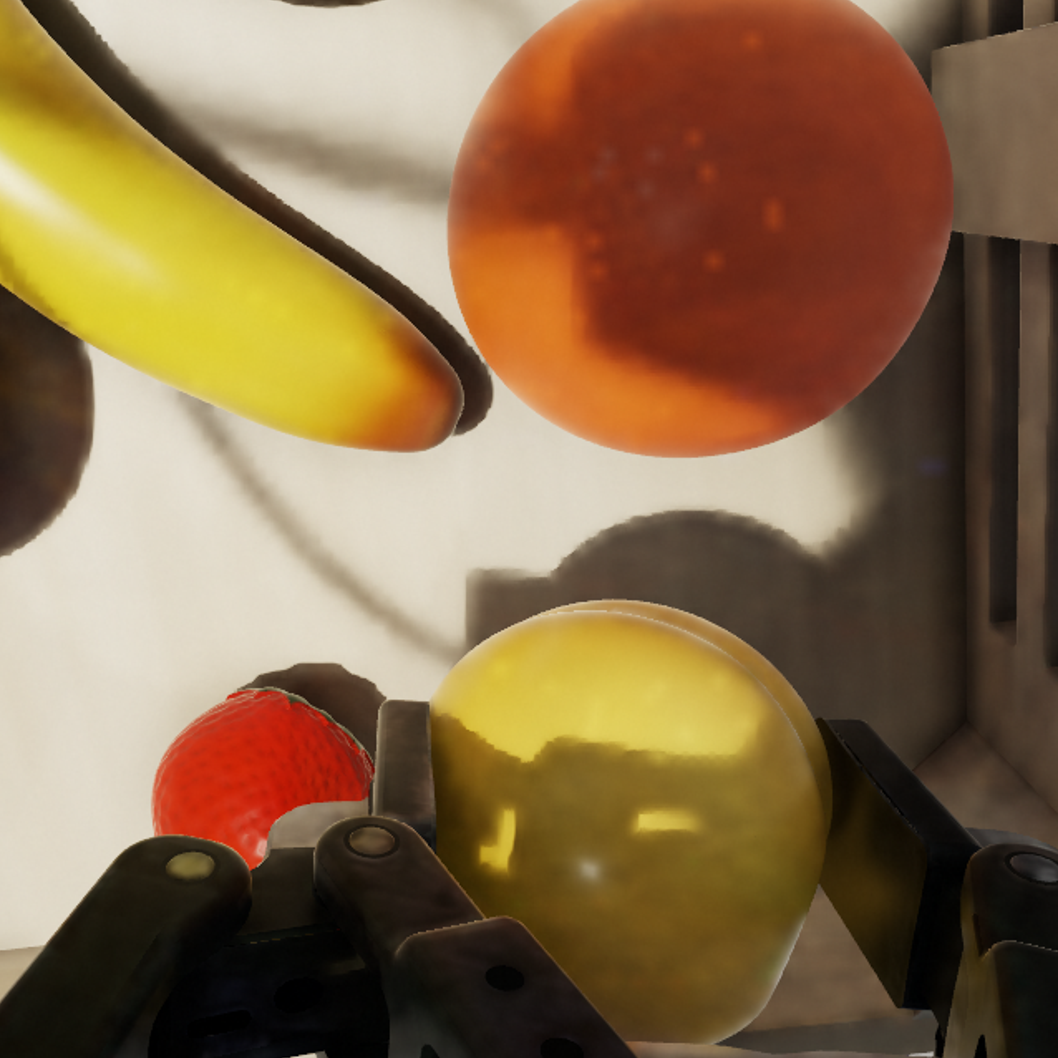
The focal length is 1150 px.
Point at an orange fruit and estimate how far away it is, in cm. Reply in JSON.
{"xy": [655, 226], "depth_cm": 14.1}
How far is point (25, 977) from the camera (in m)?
0.10
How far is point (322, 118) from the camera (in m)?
0.20
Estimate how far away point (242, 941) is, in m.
0.11
